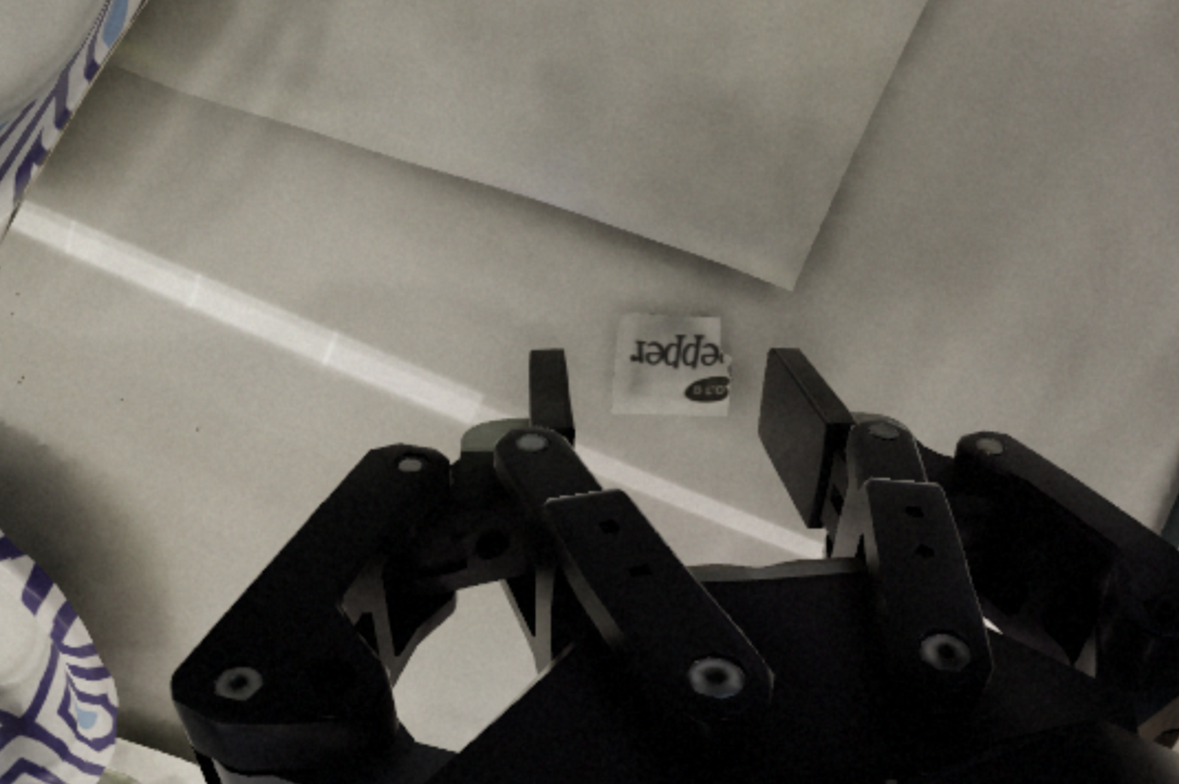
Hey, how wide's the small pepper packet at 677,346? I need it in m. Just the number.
0.026
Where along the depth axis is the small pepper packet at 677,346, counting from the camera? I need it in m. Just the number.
0.181
